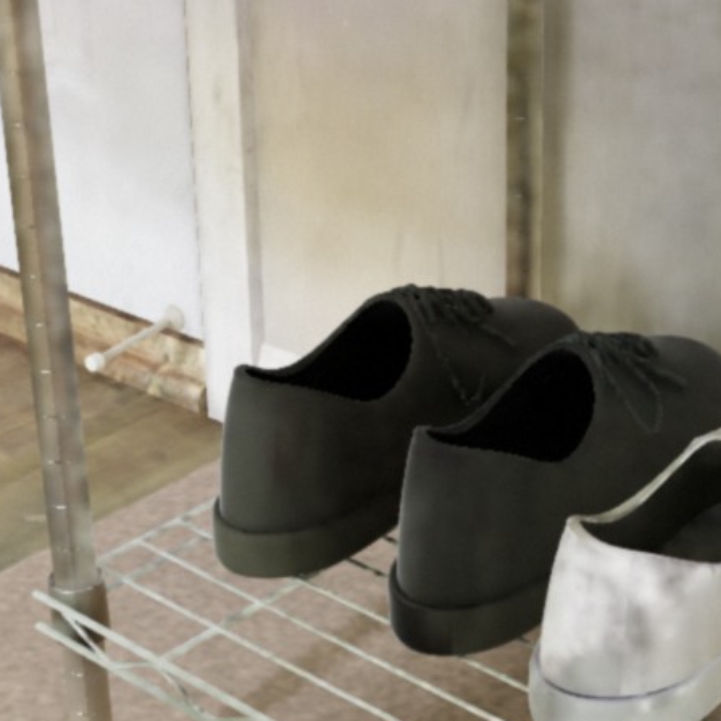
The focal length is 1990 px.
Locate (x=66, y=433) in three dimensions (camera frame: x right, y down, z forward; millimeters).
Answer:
(-145, 36, 991)

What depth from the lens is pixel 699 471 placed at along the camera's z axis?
3.323ft

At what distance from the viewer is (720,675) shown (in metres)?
0.92

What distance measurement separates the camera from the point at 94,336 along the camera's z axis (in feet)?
5.41

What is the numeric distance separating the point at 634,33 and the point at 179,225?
473 mm

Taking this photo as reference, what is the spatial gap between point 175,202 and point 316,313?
0.16 meters

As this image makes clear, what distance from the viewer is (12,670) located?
1.24 meters

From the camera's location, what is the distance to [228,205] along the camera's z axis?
4.766 ft

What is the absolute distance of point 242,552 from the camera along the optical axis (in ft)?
3.39

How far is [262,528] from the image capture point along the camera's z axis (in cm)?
103.0

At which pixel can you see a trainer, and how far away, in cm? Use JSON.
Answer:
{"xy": [618, 602], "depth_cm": 87.4}

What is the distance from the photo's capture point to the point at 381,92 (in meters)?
1.33

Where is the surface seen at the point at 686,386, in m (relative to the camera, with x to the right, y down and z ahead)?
(0.176, 0.014, 1.072)
